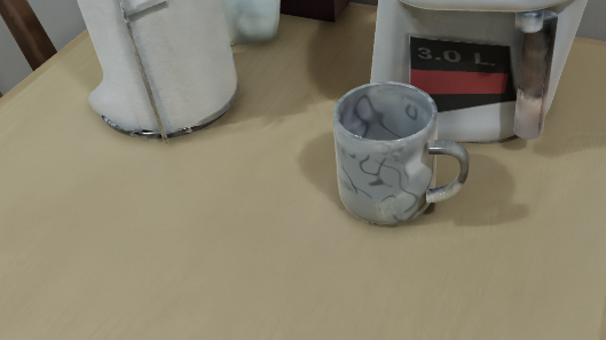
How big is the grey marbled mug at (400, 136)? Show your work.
Actual size ≈ 13.1 cm
Opposite edges: (396, 82), (407, 220)
Size in pixels = √((407 − 396)² + (220 − 82)²) = 138 px
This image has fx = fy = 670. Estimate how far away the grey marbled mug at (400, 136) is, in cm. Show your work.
Distance = focal length × actual size ÷ size in pixels = 670 × 13.1 ÷ 138 = 63.6 cm
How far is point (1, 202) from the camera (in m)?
0.681
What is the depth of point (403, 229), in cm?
64.3
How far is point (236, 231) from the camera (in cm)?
64.5
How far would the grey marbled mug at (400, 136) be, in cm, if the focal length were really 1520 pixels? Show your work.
Distance = focal length × actual size ÷ size in pixels = 1520 × 13.1 ÷ 138 = 144.3 cm
